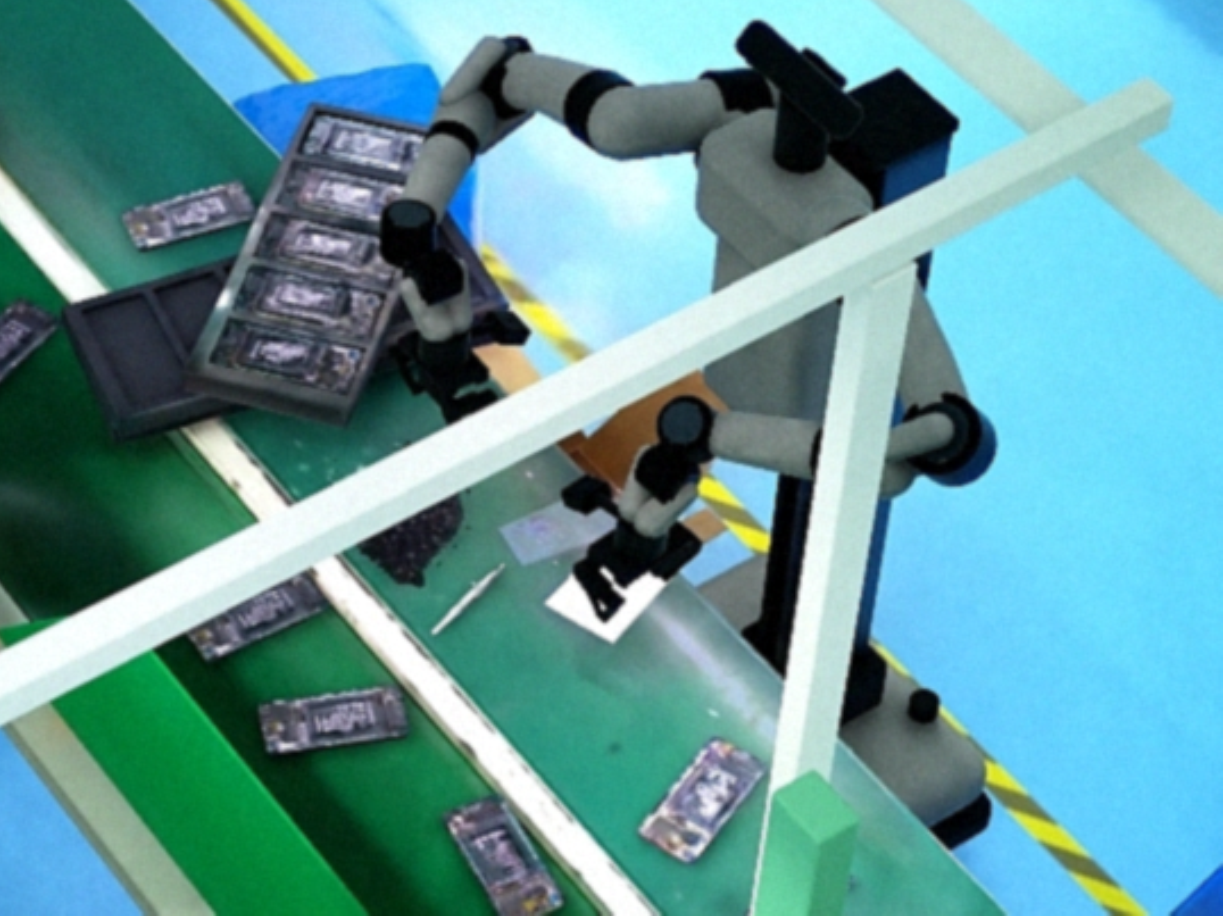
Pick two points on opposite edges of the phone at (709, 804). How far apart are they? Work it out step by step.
Actual span ≈ 7.6 cm
Edges: (677, 779), (728, 820)
Apparent span = √((728 - 677)² + (820 - 779)²) = 65 px
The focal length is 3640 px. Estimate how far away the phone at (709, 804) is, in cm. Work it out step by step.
Depth = focal length × actual span / apparent span = 3640 × 7.6 / 65 = 425.6 cm
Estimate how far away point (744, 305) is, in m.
2.87
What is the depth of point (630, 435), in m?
5.04
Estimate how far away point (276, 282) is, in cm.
446.4
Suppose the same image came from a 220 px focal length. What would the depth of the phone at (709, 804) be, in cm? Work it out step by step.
Depth = focal length × actual span / apparent span = 220 × 7.6 / 65 = 25.7 cm
